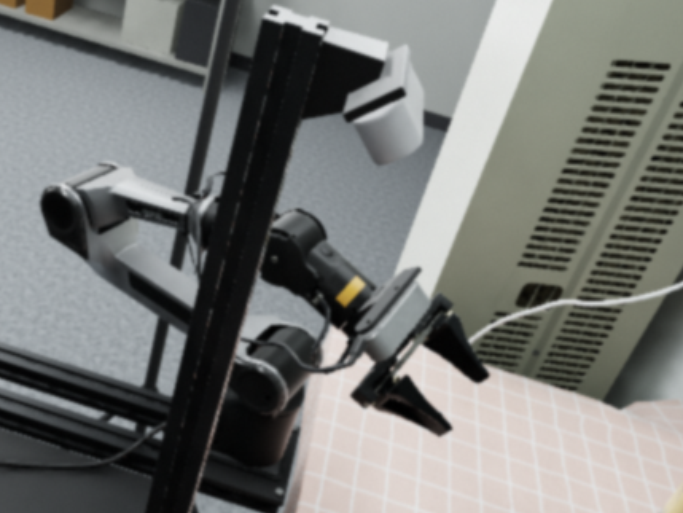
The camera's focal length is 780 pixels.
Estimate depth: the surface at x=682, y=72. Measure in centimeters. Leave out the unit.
108.4

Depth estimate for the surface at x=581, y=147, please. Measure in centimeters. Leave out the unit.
114.7

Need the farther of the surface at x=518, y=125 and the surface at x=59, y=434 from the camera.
surface at x=518, y=125

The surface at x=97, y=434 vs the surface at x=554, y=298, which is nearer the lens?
surface at x=97, y=434

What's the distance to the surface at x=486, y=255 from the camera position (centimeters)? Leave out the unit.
124.6

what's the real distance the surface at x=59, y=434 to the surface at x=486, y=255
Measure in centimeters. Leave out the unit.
69.8

